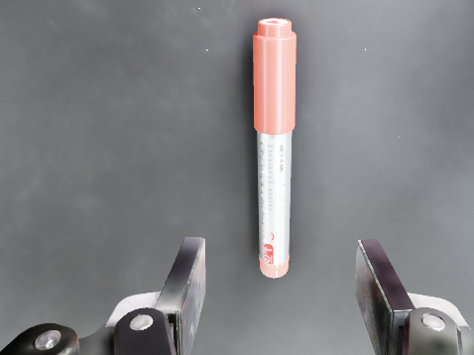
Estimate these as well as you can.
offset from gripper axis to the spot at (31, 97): left: 11.7 cm; up: 4.7 cm
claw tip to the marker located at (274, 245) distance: 7.5 cm
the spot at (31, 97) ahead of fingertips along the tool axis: 6.6 cm
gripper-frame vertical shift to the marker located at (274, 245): down: 3.2 cm
